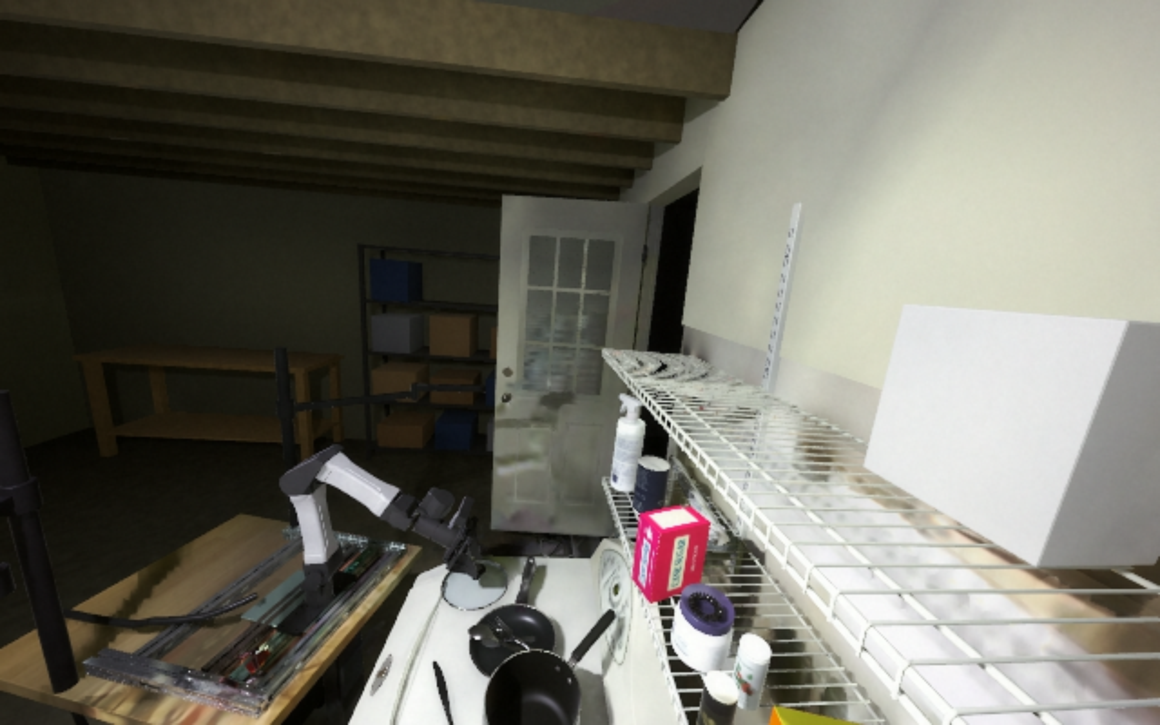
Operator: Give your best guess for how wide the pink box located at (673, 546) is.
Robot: Roughly 13.9cm
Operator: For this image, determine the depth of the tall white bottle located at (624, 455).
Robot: Roughly 108.4cm
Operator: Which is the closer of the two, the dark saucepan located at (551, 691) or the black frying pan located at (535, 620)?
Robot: The dark saucepan
